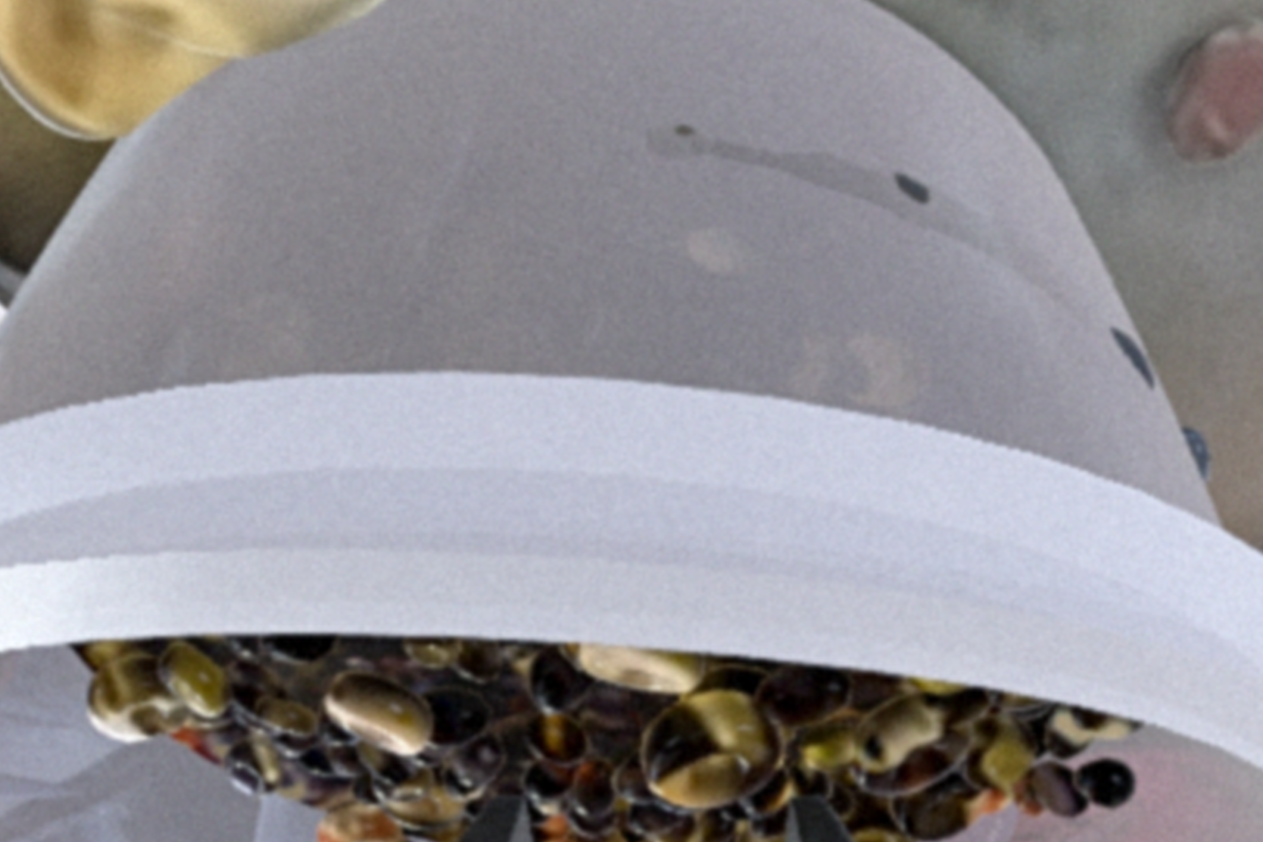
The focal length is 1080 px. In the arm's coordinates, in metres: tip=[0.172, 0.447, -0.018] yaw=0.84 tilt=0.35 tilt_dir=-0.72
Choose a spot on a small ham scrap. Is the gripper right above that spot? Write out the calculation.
Small ham scrap: pixel (1233, 76)
Going straight down, the gripper lands at: (660, 488)
Gap right in the picture ≈ 0.080 m
Gap up in the picture ≈ 0.035 m
Picture right, in the arm's axes = (cos(yaw), sin(yaw)) = (cos(0.84), sin(0.84)) = (0.667, 0.745)
Picture up, in the arm's axes = (-sin(yaw), cos(yaw)) = (-0.745, 0.667)
Move = gap right · picture right + gap up · picture up = 0.080 · (0.667, 0.745) + 0.035 · (-0.745, 0.667) = (0.027, 0.083) m
Target = tip + move = (0.172, 0.447) + (0.027, 0.083) = (0.199, 0.530) m
Distance to move = √(0.027² + 0.083²) = 0.087 m
Lined up (within 0.02 m)? 0.087 ≥ 0.02, so no
